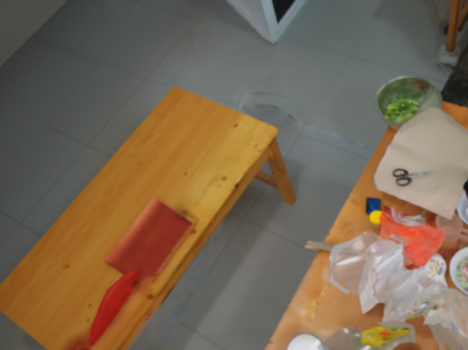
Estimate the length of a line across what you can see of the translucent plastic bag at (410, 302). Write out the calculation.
Physical size: about 9.1 cm
Endpoints: (396, 289), (423, 313)
Apparent size = sqrt((423 - 396)^2 + (313 - 289)^2) = 36 px
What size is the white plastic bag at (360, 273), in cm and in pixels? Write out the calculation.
Physical size: about 20.8 cm
Endpoints: (343, 292), (392, 241)
Apparent size = sqrt((392 - 343)^2 + (292 - 241)^2) = 71 px
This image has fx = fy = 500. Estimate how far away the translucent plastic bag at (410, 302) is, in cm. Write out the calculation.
Depth = focal length * physical size / apparent size = 500 * 9.1 / 36 = 126.4 cm
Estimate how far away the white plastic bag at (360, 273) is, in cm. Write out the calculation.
Depth = focal length * physical size / apparent size = 500 * 20.8 / 71 = 146.5 cm
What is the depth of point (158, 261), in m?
1.87
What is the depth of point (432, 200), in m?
1.55
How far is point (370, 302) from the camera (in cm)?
140.9
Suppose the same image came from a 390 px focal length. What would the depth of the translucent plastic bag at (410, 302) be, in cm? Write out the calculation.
Depth = focal length * physical size / apparent size = 390 * 9.1 / 36 = 98.6 cm
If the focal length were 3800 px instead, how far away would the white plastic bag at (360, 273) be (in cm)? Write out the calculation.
Depth = focal length * physical size / apparent size = 3800 * 20.8 / 71 = 1113.2 cm
